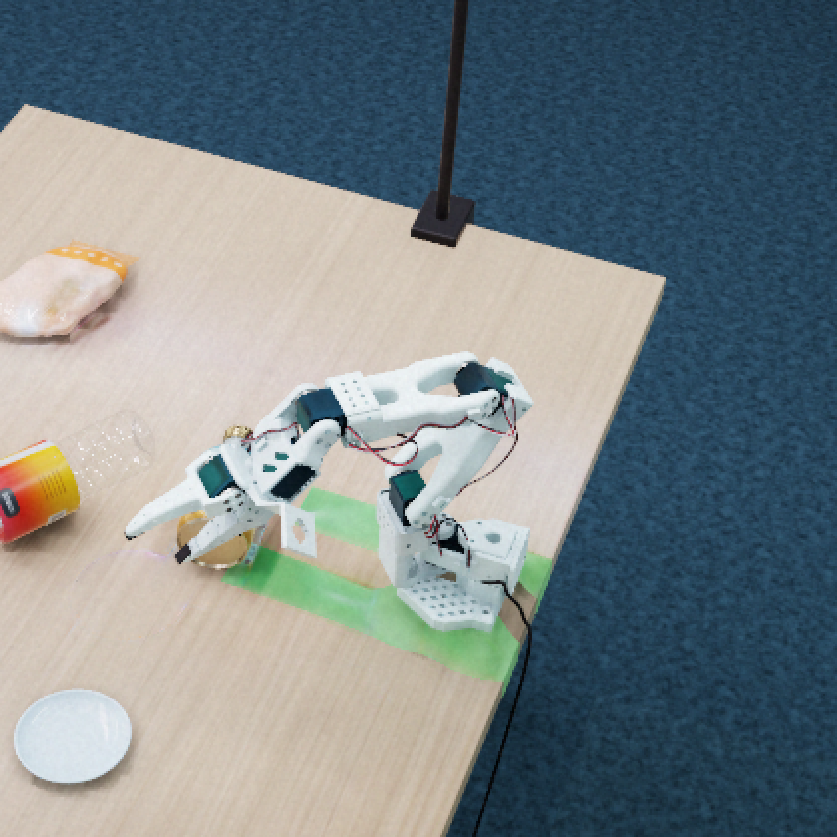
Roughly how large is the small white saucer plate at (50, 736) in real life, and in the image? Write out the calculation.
True size ≈ 9.0 cm
Edge pixels: (14, 736), (131, 736)
Apparent size = 131 - 14 = 117 px
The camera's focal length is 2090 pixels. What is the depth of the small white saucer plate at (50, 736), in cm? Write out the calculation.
Distance = focal length * true size / apparent size = 2090 * 9.0 / 117 = 160.8 cm
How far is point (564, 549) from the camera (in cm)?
278.2
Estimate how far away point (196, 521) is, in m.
1.752
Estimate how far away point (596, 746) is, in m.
2.545
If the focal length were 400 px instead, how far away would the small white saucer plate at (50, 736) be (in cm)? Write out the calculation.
Distance = focal length * true size / apparent size = 400 * 9.0 / 117 = 30.8 cm
